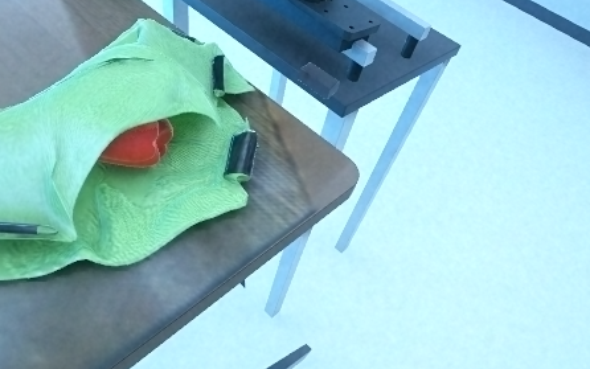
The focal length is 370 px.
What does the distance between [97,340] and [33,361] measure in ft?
0.083

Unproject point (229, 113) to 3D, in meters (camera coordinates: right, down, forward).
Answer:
(-0.053, -0.058, 0.316)

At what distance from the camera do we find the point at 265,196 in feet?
0.887

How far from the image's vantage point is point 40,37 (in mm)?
342

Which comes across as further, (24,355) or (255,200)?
(255,200)

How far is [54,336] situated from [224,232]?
0.100m

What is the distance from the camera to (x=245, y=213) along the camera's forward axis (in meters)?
0.257

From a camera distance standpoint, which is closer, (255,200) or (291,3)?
(255,200)

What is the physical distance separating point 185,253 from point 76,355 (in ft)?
0.236

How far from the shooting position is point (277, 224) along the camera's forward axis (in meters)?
0.256

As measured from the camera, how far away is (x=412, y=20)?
1.770 ft

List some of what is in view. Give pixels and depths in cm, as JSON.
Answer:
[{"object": "green cloth", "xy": [45, 226], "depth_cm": 19.5}]

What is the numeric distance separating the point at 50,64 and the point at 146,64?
0.401 ft

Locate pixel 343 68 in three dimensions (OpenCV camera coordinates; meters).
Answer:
(0.067, -0.158, 0.512)

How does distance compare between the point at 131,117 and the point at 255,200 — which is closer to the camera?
the point at 131,117

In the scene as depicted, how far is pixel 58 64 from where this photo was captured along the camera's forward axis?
32.3 centimetres

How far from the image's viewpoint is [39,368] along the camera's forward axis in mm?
175

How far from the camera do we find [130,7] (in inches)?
16.06
